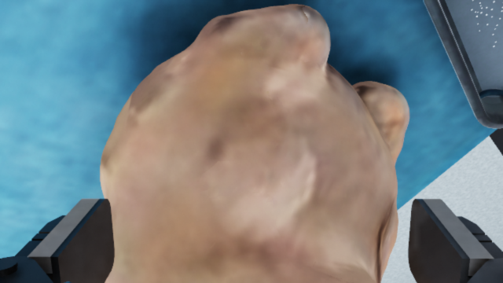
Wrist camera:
jaw tips to the surface at (x=295, y=35) forward along the gripper's axis (centimetres):
7
the surface at (x=324, y=130) lateral side vs the fingertips:
right
the surface at (x=302, y=233) separation from fingertips (centimetres):
3
the surface at (x=295, y=35) lateral side vs the fingertips:
right
